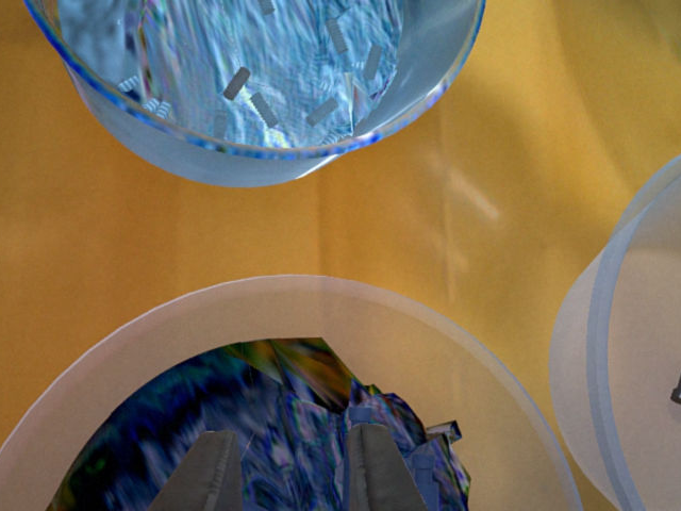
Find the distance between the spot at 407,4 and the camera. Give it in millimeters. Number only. 229
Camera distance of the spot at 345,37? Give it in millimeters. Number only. 225
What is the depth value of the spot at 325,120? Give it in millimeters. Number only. 224
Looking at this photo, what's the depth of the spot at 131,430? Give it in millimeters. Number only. 163
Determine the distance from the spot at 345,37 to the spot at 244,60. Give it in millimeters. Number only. 35
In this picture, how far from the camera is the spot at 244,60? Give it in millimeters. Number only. 217
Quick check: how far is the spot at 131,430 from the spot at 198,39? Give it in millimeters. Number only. 117
